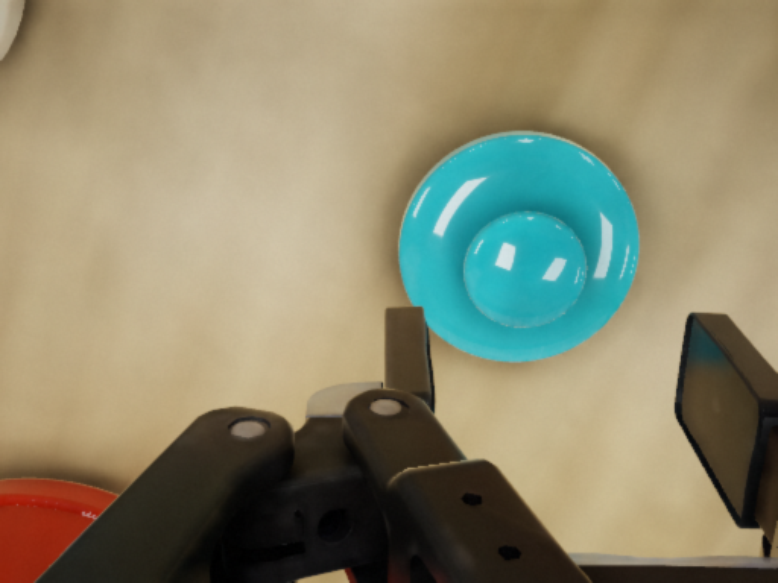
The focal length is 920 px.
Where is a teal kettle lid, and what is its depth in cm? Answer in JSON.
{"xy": [524, 240], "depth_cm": 19.9}
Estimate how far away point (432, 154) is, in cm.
21.7
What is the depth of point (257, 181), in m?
0.22
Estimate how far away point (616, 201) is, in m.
0.21
